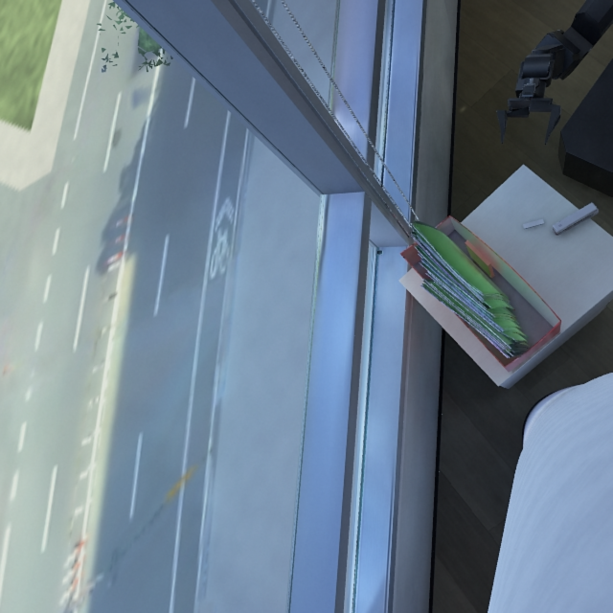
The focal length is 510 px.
range to the surface at (529, 104)	1.29 m
which nearer the surface at (570, 204) or the surface at (464, 277)	the surface at (464, 277)
the stapler seen at (559, 226) depth from viewpoint	1.33 m
farther from viewpoint the surface at (601, 355) vs the surface at (489, 213)	the surface at (601, 355)
sensor-to-surface at (437, 565) distance	2.06 m
Distance (the stapler seen at (559, 226), the surface at (570, 204))	0.08 m
